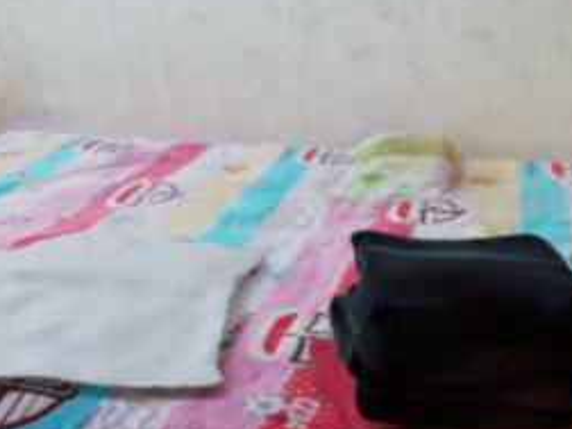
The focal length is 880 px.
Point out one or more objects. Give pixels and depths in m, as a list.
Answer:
- folded black garment (539, 287): 0.821 m
- folded black trousers (491, 396): 0.832 m

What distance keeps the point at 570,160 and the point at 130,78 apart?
119.0 cm

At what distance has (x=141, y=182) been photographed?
1996mm

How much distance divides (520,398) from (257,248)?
0.80 meters

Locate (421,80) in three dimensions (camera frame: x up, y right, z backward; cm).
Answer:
(33.5, 33.9, -224.9)

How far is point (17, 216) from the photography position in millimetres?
1746

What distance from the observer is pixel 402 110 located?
2281mm

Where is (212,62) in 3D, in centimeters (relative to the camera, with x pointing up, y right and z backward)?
(40.4, -19.8, -238.8)

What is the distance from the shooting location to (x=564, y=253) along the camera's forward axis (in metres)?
1.54

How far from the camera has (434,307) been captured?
812mm

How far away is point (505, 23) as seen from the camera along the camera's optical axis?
2.16 metres

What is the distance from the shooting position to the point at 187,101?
2.44 m

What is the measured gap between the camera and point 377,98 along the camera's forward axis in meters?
2.29
